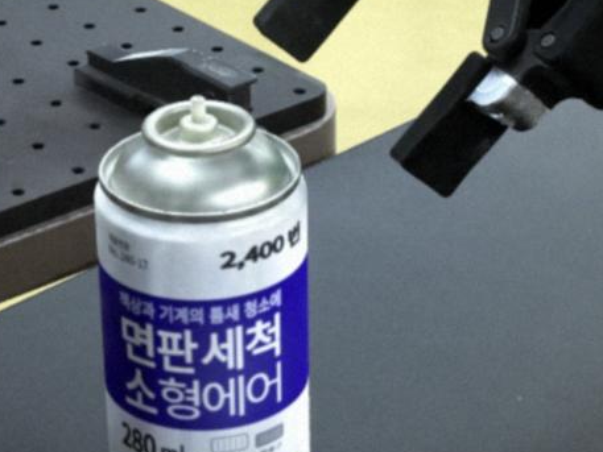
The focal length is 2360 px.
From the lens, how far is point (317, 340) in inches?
35.59

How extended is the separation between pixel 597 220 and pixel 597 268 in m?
0.040

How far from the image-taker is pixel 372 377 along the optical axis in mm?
881

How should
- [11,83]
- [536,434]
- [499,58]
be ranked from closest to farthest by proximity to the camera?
[499,58]
[536,434]
[11,83]

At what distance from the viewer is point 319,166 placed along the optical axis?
1.030m

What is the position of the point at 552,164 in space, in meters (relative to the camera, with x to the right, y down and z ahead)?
(0.109, -0.027, 1.030)

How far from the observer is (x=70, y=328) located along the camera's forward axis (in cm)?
91.3

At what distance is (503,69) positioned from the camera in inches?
24.82

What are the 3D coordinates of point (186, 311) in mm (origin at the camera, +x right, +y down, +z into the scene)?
(-32, 24, 656)

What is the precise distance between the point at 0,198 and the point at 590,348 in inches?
9.83

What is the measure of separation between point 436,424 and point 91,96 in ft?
0.906

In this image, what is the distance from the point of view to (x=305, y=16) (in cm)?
71.3

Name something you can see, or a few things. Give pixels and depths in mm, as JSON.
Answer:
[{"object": "spray can", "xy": [190, 178], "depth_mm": 648}]

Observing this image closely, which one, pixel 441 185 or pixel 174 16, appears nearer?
pixel 441 185

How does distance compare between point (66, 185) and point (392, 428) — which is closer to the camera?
point (392, 428)

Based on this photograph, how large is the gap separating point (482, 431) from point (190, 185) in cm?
23.8

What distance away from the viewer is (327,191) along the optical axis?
1009 millimetres

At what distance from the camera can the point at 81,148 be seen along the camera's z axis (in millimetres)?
1007
